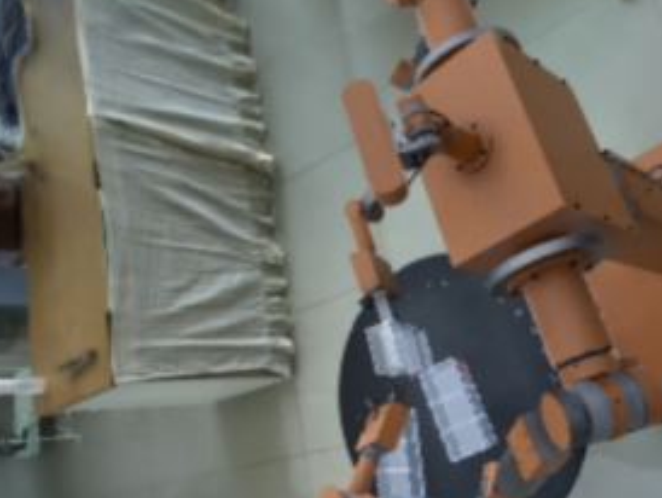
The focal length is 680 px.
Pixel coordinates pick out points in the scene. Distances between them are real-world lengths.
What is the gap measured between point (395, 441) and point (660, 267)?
714mm

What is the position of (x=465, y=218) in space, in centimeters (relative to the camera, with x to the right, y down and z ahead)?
(17.8, -4.0, 88.7)

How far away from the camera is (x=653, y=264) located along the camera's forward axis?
1425mm

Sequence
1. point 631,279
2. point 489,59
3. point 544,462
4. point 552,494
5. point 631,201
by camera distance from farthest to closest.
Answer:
point 631,279 → point 552,494 → point 631,201 → point 489,59 → point 544,462

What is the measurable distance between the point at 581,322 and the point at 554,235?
0.12 m

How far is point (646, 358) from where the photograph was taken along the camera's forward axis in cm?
168.2

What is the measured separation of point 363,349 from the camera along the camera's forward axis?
1760mm

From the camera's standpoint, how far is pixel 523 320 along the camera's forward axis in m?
1.46

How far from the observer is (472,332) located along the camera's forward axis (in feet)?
5.05

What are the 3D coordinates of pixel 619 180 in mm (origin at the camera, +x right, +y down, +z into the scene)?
(497, -118, 1143)

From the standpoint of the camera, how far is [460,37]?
0.95m

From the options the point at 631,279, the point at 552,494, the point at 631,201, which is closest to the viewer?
the point at 631,201

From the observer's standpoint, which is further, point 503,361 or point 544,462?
point 503,361

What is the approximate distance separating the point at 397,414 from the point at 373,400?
84mm

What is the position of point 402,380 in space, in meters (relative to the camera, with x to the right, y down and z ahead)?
(0.151, 0.278, 1.409)

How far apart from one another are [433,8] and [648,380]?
618 mm

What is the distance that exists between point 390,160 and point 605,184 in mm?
373

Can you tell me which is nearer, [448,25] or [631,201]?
[448,25]

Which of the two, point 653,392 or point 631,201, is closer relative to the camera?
point 653,392

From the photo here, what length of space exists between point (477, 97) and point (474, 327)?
757mm

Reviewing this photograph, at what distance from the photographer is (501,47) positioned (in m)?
0.90

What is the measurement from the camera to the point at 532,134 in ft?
2.73

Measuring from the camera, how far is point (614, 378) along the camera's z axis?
2.681ft
